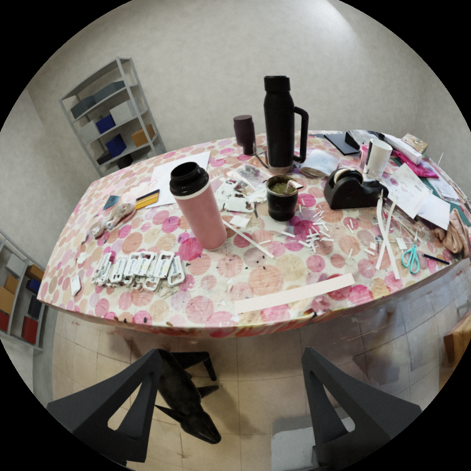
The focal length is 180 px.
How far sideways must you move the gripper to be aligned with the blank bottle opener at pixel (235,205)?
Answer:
Right 0.2 centimeters.
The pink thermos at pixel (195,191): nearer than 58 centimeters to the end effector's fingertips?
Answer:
Yes.
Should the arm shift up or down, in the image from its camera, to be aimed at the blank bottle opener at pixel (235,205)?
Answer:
Up.
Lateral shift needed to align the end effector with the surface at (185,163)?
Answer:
Left 9.1 centimeters.
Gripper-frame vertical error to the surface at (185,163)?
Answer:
Up 14.0 centimeters.
